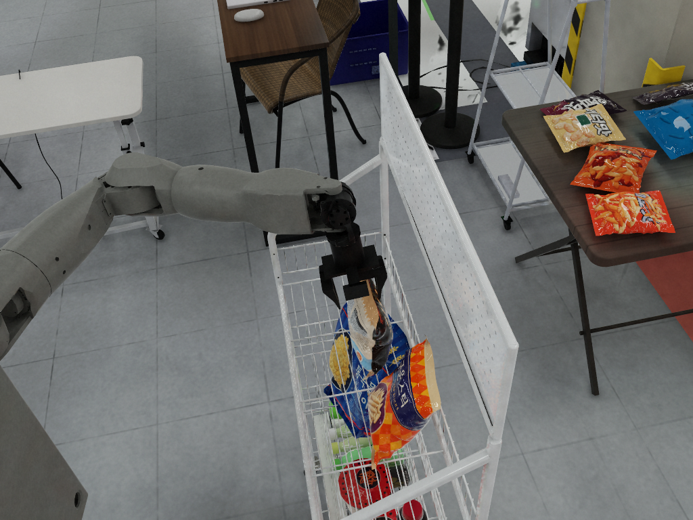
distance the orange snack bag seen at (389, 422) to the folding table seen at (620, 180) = 3.8 feet
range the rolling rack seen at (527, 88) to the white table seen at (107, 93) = 5.6 feet
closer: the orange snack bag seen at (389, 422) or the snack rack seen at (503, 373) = The snack rack
